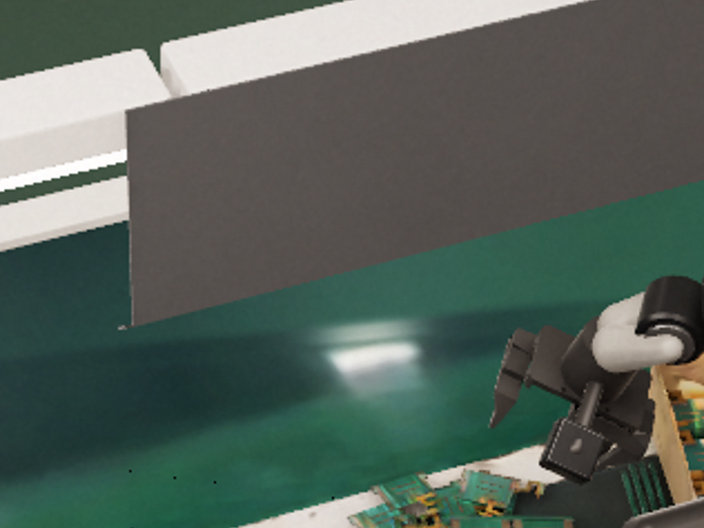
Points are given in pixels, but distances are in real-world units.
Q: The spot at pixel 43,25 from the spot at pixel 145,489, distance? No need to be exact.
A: 0.7 meters.
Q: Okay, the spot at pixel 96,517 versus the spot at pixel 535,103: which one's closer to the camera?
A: The spot at pixel 535,103.
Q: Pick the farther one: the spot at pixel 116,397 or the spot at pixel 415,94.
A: The spot at pixel 116,397.
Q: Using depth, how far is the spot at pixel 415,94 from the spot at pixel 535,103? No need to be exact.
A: 0.1 meters.
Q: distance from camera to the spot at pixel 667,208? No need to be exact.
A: 3.4 meters.
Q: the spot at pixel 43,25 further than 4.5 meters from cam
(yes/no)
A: No.
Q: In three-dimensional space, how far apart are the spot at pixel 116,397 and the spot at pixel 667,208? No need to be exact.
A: 0.6 meters.
